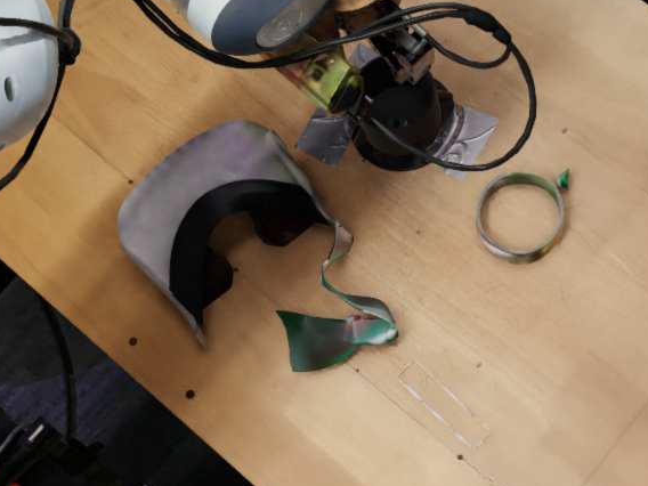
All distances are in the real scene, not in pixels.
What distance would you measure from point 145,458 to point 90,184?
35.06 inches

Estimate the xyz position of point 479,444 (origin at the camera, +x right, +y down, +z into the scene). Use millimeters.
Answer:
(141, 182, 1446)

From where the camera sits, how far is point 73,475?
160.0 cm

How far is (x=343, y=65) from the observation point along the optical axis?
4.052 ft

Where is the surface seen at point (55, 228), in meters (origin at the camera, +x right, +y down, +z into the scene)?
(-0.267, -0.014, 1.602)

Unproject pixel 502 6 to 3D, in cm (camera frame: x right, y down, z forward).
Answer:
(17.5, -23.2, 158.4)

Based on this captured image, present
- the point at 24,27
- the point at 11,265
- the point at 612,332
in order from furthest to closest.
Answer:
the point at 11,265
the point at 612,332
the point at 24,27

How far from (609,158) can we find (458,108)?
15.4 centimetres

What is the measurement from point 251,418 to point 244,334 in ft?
0.269

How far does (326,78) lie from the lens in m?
1.239

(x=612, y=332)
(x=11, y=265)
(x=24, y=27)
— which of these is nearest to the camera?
(x=24, y=27)

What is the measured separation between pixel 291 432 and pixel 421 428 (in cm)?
12.2

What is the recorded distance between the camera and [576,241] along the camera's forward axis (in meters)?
1.492

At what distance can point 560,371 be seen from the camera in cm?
145.6

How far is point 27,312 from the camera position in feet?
8.293

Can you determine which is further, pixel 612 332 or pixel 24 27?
pixel 612 332

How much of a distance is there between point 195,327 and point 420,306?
211 mm

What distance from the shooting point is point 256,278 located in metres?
1.543

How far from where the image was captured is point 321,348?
1.499 meters

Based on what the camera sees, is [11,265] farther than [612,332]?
Yes

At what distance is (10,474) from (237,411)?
0.222 m

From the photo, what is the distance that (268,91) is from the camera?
160.4 cm
